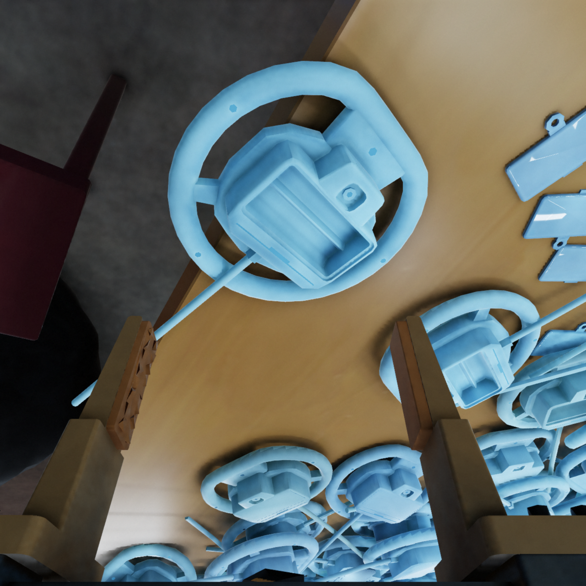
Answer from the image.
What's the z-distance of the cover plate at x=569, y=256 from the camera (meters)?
0.231
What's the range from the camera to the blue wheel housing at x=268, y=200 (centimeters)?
16.2
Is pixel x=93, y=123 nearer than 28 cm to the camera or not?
No.
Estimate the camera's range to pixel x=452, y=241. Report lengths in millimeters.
214
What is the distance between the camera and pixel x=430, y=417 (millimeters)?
103
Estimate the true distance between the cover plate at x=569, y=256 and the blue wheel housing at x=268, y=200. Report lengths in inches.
6.9
